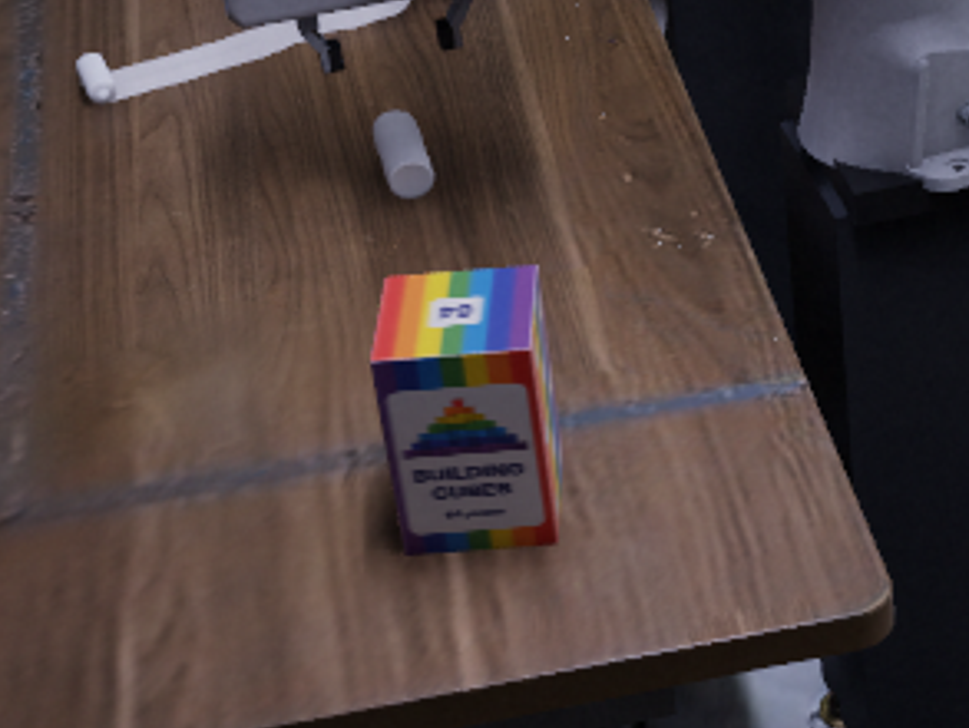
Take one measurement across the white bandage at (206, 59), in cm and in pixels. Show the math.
Physical size ≈ 15.2 cm
Opposite edges: (83, 80), (284, 47)
Size in pixels = √((284 − 83)² + (80 − 47)²) = 204 px
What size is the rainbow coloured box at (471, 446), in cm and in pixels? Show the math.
Physical size ≈ 14.9 cm
Opposite edges: (449, 271), (484, 549)
Size in pixels = √((484 − 449)² + (549 − 271)²) = 280 px
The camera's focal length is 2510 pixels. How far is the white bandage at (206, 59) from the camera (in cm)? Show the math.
Distance from the camera = focal length × physical size / size in pixels = 2510 × 15.2 / 204 = 187.0 cm
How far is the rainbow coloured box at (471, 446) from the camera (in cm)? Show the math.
Distance from the camera = focal length × physical size / size in pixels = 2510 × 14.9 / 280 = 133.6 cm
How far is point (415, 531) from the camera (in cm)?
133.5
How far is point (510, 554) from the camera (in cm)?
133.9
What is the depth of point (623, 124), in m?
1.75
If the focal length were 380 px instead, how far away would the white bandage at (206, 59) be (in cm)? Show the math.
Distance from the camera = focal length × physical size / size in pixels = 380 × 15.2 / 204 = 28.3 cm
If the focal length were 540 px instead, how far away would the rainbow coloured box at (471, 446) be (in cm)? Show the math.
Distance from the camera = focal length × physical size / size in pixels = 540 × 14.9 / 280 = 28.7 cm
